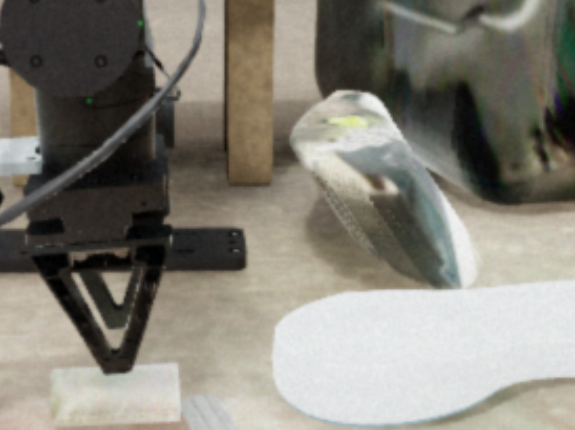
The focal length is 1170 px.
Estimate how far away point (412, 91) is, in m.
1.059
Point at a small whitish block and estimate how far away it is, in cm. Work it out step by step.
Location: (101, 391)
Endpoints: (50, 398), (178, 392)
Apparent size = √((178 − 50)² + (398 − 392)²) = 128 px
Real size ≈ 6.5 cm
Distance = focal length × real size / apparent size = 1170 × 6.5 / 128 = 59.4 cm
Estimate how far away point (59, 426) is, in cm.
60.6
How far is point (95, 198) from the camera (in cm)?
53.8
